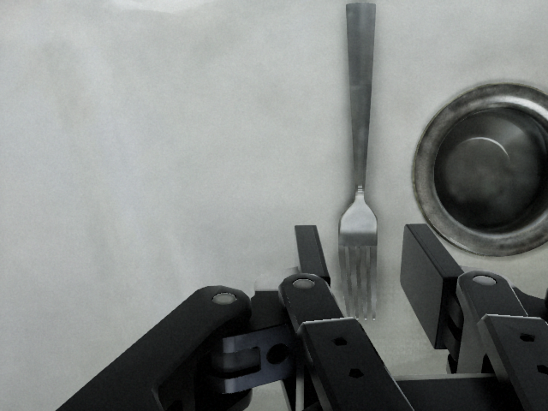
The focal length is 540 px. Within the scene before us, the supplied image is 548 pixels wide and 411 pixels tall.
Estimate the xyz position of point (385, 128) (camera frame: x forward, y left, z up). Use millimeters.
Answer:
(355, -73, 51)

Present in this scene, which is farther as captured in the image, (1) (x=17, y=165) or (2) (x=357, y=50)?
(2) (x=357, y=50)

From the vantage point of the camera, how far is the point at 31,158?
0.272m

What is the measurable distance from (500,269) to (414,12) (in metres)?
0.177

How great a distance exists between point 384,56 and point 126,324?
0.764 ft

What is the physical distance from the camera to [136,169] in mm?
347

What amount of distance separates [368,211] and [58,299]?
0.634 ft

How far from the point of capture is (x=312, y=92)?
1.161 feet

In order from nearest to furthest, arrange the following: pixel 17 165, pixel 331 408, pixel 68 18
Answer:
pixel 331 408, pixel 17 165, pixel 68 18

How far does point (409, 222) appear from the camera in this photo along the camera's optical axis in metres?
0.360

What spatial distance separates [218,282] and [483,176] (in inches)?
8.21

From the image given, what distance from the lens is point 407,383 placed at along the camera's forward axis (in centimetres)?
9.7

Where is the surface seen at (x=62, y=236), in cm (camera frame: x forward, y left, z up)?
(28.4, 11.0, -1.6)

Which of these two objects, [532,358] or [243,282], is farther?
[243,282]

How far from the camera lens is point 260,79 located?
0.354 m

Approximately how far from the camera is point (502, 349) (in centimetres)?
9.4

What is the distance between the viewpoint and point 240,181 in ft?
1.176
